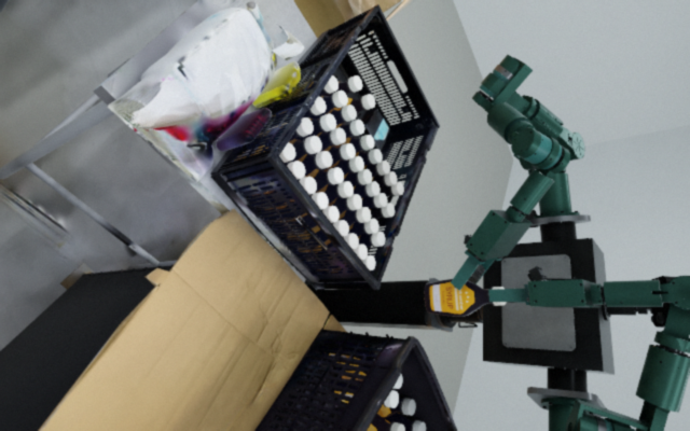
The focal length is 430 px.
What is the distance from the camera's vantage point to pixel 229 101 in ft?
2.768

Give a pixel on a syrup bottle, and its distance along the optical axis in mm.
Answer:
(447,305), 908 mm

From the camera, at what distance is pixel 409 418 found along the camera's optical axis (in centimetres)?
109.5

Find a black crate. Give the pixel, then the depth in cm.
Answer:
[231,170], 85.4 cm

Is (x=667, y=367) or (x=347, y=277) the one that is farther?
(x=347, y=277)

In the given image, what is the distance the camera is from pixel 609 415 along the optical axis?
706 mm

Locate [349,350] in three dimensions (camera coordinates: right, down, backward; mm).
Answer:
(11, 308, -978)

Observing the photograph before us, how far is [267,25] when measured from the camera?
109.5cm

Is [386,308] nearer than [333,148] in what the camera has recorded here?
No

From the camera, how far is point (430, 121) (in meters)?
1.345

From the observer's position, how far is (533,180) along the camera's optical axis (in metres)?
0.809

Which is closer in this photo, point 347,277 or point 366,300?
point 347,277

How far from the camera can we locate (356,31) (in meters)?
1.065

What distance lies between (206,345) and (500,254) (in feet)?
2.014

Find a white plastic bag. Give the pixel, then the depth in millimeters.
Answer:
(205,65), 787 millimeters

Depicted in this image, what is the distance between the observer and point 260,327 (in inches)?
36.78

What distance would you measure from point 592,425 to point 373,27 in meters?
1.043

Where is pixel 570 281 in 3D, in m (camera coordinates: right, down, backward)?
(0.379, 0.111, -0.721)

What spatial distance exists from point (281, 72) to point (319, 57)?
11.1 centimetres

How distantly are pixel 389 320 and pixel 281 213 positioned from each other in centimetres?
64.3
